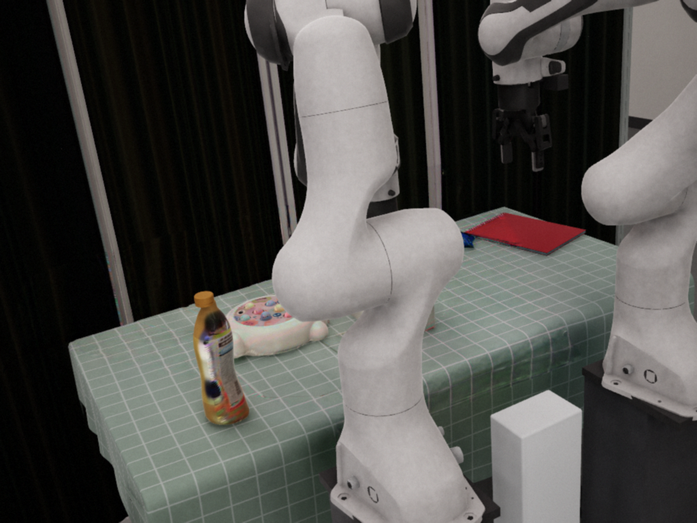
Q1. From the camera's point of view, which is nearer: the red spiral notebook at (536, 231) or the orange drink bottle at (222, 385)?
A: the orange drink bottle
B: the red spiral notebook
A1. A

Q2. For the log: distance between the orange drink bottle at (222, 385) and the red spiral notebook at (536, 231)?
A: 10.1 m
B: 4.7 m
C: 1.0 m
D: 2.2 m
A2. C

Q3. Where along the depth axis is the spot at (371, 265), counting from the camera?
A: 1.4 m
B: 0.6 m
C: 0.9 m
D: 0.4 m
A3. C

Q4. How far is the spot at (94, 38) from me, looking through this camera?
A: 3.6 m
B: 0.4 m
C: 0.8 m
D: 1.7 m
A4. D

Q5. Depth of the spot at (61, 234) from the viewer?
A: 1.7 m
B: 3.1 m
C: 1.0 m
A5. A

